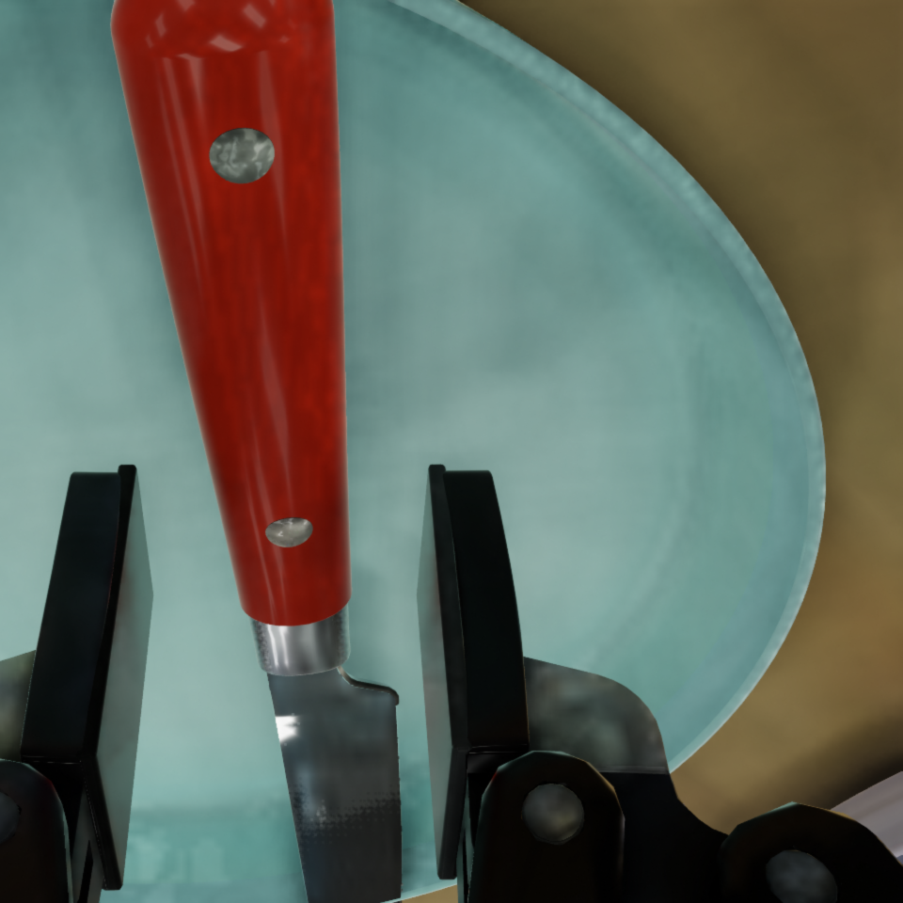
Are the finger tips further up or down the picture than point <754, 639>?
up
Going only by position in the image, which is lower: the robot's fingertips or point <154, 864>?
point <154, 864>
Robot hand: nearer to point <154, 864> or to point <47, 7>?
point <47, 7>
